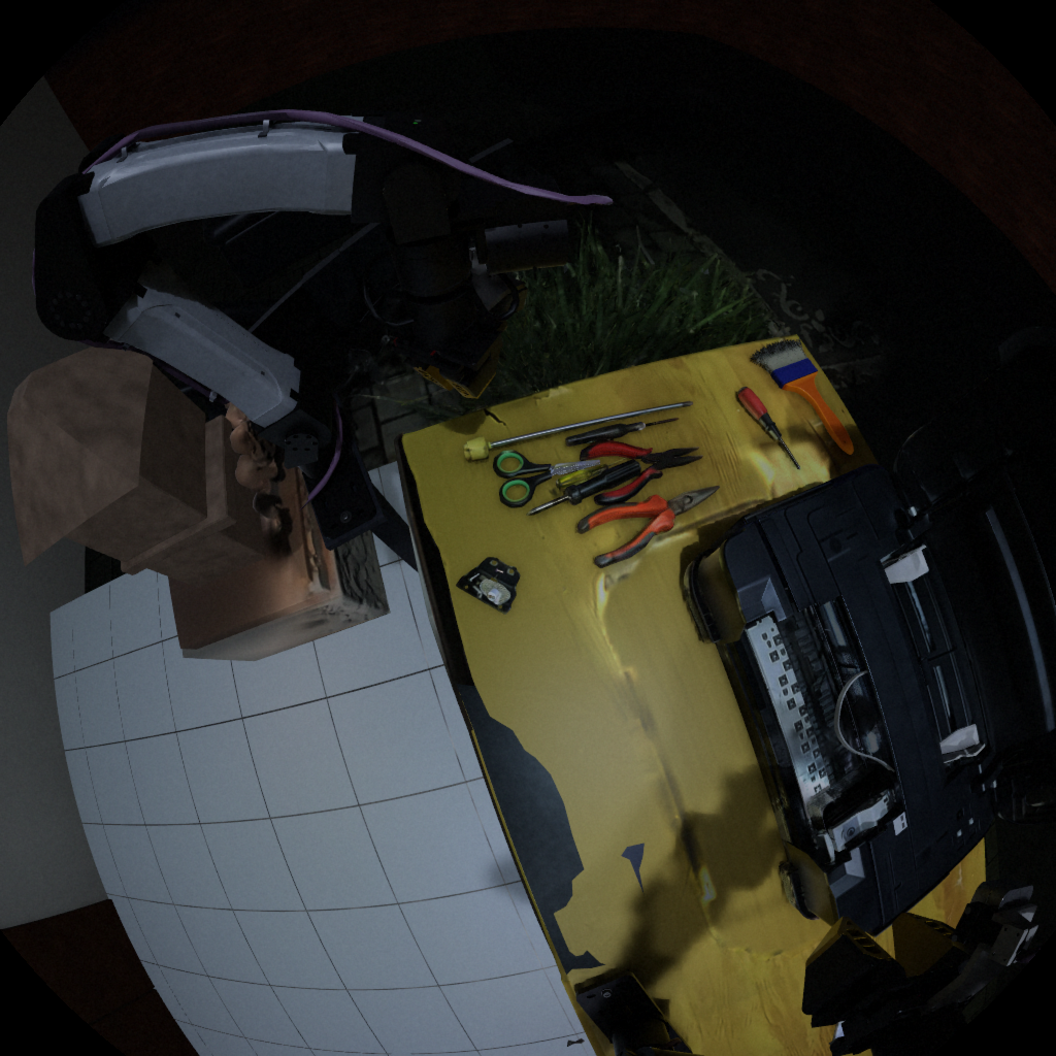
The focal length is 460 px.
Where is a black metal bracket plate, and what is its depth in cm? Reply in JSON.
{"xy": [472, 588], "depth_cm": 48.6}
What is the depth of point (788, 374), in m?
0.550
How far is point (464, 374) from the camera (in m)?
0.383
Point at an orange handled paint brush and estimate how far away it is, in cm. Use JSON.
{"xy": [801, 372], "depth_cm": 55.1}
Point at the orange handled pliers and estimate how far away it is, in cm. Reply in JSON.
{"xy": [658, 513], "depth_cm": 49.5}
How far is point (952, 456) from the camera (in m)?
0.313
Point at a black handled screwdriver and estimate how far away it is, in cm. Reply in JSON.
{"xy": [573, 491], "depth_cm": 49.6}
